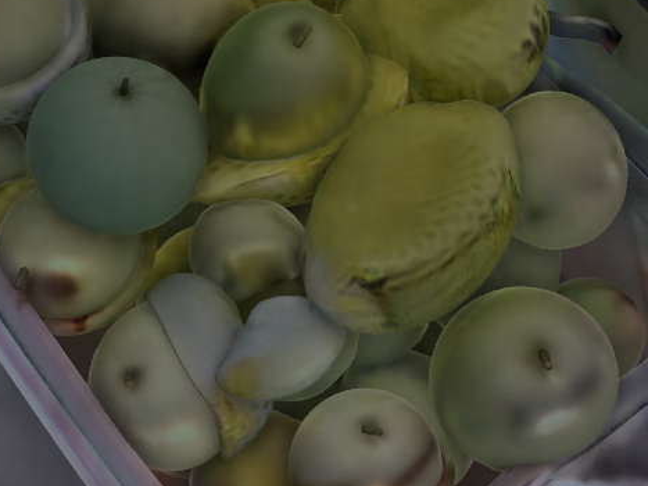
the pale green melon at pixel (x=95, y=121) grip opening	10.1 centimeters
